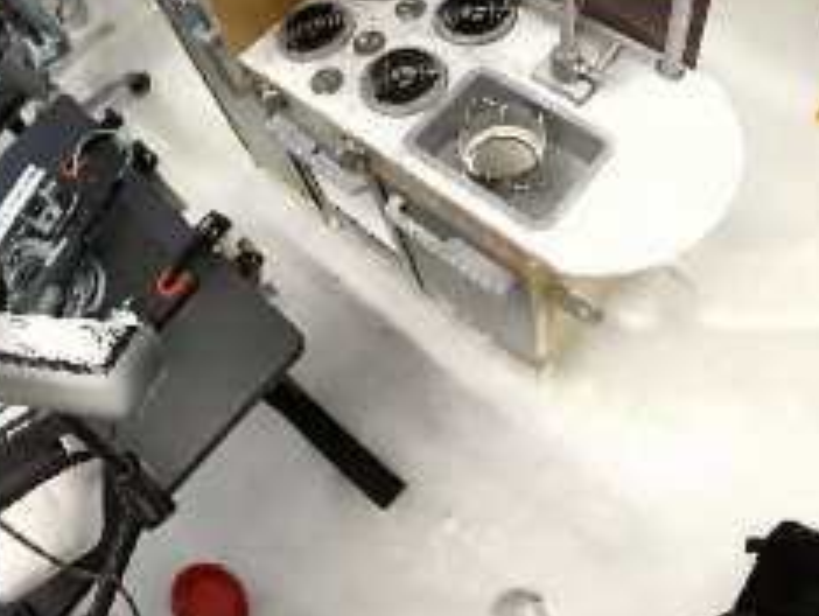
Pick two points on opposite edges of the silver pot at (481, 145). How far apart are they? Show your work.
Actual size ≈ 13.2 cm
Edges: (455, 143), (545, 153)
Size in pixels = √((545 - 455)² + (153 - 143)²) = 91 px
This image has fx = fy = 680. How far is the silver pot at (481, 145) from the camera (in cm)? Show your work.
Distance from the camera = focal length × actual size / size in pixels = 680 × 13.2 / 91 = 98.6 cm
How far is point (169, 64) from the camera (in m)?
1.843
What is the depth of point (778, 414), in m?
1.273
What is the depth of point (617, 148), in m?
0.910
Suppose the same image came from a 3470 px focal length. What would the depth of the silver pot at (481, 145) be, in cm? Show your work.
Distance from the camera = focal length × actual size / size in pixels = 3470 × 13.2 / 91 = 503.3 cm
